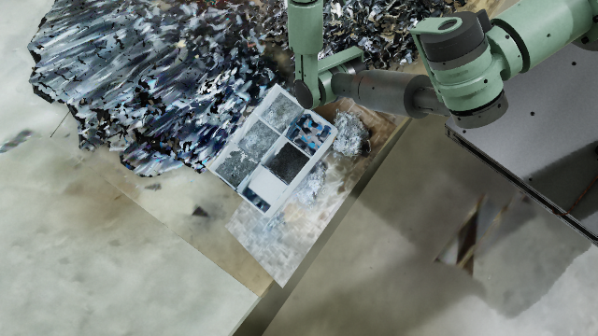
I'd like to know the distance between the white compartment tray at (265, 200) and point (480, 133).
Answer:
About 2.6ft, straight-line.
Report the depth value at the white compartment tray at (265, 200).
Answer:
Around 5.0ft.
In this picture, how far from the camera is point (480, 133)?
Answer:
I'd estimate 6.6ft.
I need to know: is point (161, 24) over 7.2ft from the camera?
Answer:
Nope.
